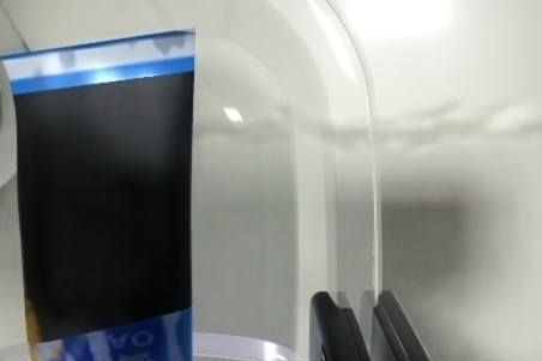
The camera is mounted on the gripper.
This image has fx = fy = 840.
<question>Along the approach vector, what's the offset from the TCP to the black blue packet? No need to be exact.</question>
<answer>0.04 m.</answer>
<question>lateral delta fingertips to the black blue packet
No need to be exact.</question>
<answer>0.06 m left.</answer>
